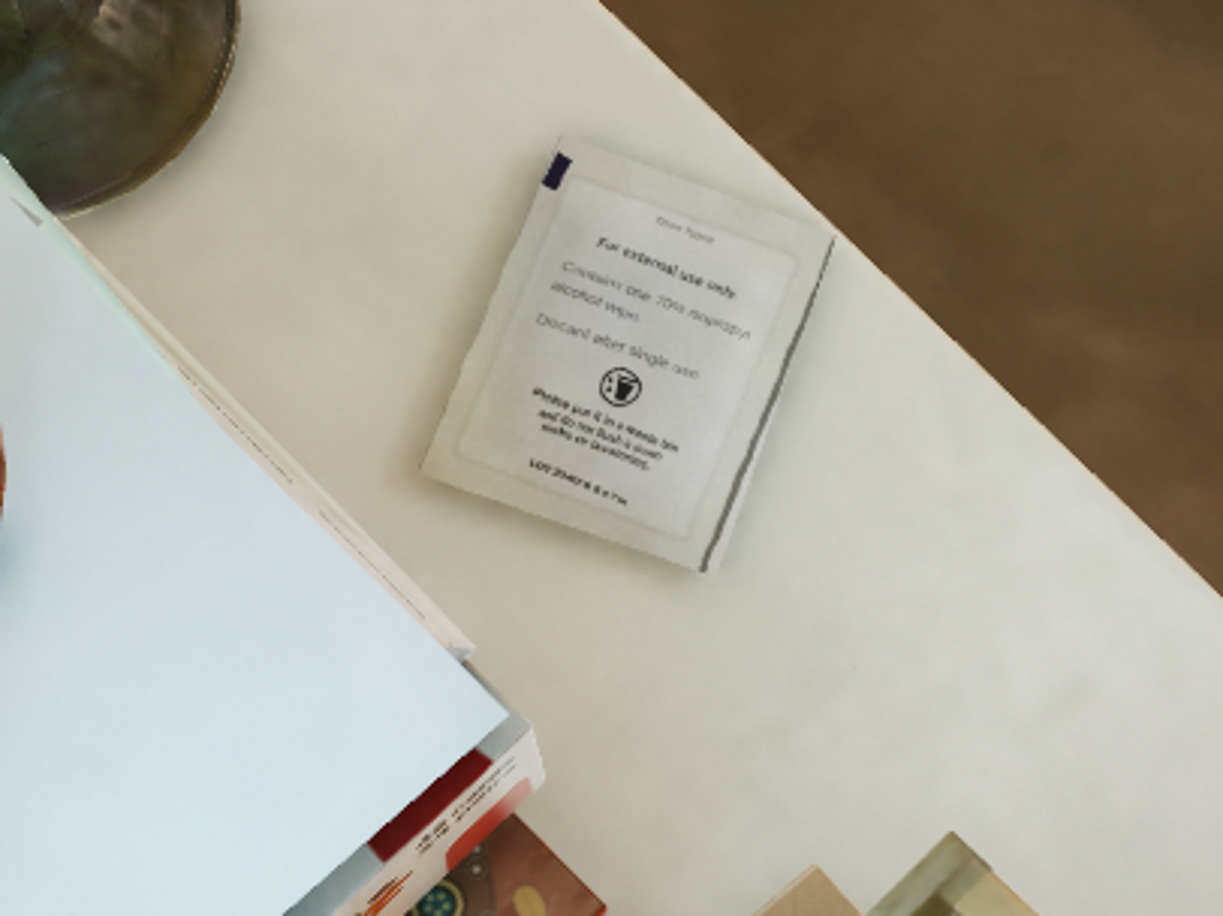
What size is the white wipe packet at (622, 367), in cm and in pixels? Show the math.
Actual span ≈ 8.1 cm
Edges: (566, 523), (691, 181)
Span in the image = √((691 − 566)² + (523 − 181)²) = 364 px
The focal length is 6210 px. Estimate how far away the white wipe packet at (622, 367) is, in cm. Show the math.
Depth = focal length × actual span ÷ span in the image = 6210 × 8.1 ÷ 364 = 138.2 cm
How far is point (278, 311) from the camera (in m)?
1.332
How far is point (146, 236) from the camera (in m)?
1.337
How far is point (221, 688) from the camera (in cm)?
117.8
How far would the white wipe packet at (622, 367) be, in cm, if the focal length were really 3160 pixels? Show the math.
Depth = focal length × actual span ÷ span in the image = 3160 × 8.1 ÷ 364 = 70.3 cm
